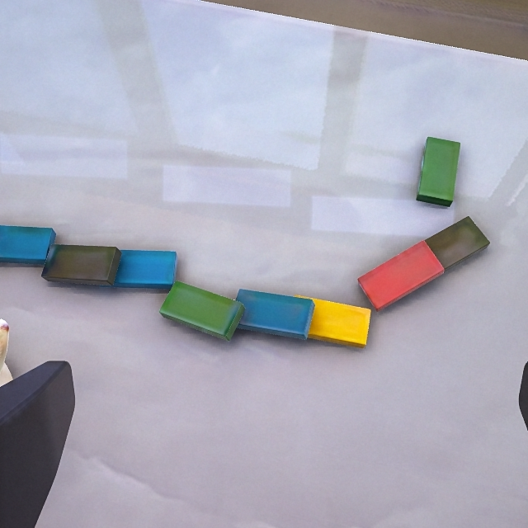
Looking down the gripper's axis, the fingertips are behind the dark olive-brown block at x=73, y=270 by two hundred twenty millimetres.
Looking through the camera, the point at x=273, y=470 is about three hundred seventeen millimetres away.
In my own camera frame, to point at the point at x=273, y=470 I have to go down.
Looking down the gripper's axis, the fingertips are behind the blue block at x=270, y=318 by one hundred ninety-nine millimetres.
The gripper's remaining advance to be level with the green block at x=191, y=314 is two hundred two millimetres.
